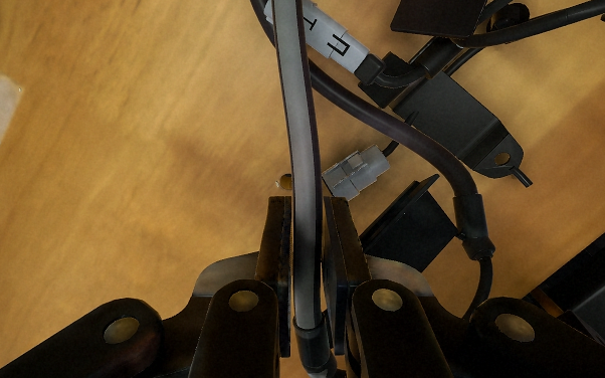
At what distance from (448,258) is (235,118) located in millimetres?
142

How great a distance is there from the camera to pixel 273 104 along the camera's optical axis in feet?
0.564

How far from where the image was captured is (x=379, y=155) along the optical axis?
0.164m

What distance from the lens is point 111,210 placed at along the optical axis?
195 mm

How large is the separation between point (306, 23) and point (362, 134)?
0.234 feet

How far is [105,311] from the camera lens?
5.6cm

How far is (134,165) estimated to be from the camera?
186 mm

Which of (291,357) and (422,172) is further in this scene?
(291,357)

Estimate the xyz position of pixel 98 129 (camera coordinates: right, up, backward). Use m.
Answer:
(-0.108, 0.032, -0.180)

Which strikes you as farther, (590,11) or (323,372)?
(323,372)

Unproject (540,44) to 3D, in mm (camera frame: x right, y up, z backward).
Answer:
(109, 66, -159)

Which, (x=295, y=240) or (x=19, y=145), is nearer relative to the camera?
(x=295, y=240)

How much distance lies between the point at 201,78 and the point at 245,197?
0.066 meters

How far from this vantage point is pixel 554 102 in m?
0.167

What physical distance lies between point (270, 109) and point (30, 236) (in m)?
0.165

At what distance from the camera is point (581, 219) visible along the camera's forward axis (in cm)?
18.7

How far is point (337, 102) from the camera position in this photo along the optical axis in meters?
0.138

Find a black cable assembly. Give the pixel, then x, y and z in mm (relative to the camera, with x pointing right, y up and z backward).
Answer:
[397, 234], at (32, -16, -118)
